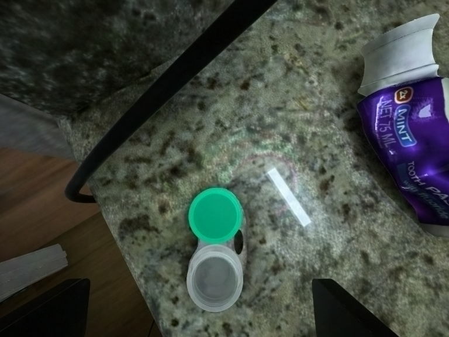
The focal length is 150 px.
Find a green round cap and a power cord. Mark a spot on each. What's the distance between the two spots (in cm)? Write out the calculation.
Green round cap: pixel (213, 215), depth ≈ 8.3 cm
Power cord: pixel (135, 120), depth ≈ 5.3 cm
Gap across the image ≈ 5.0 cm
Depth gap = 8.3 - 5.3 = 3.0 cm
Distance = √(gap across the image² + depth gap²) = √(5.0² + 3.0²) = 5.8 cm
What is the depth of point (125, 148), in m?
0.106
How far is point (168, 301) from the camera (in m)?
0.093
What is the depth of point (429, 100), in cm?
8.8
